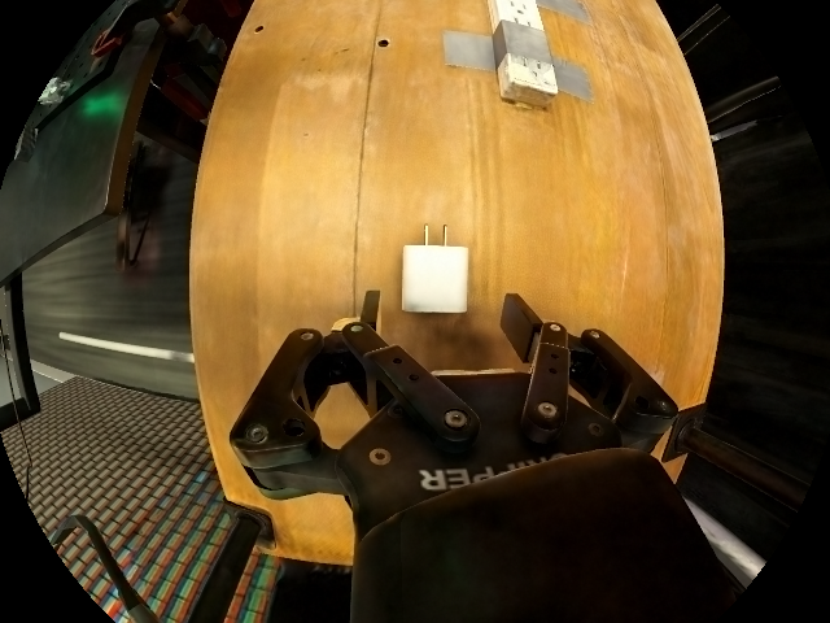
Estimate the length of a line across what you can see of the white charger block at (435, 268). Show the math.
Physical size ≈ 4.1 cm
Edge pixels: (403, 267), (467, 269)
Size in pixels = √((467 − 403)² + (269 − 267)²) = 64 px
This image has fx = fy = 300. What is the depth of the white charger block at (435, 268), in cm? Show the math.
Depth = focal length × physical size / size in pixels = 300 × 4.1 / 64 = 19.2 cm
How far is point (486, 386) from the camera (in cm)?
8.9
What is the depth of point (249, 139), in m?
0.185
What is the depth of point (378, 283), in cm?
20.8
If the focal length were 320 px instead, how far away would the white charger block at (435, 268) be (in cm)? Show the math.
Depth = focal length × physical size / size in pixels = 320 × 4.1 / 64 = 20.5 cm
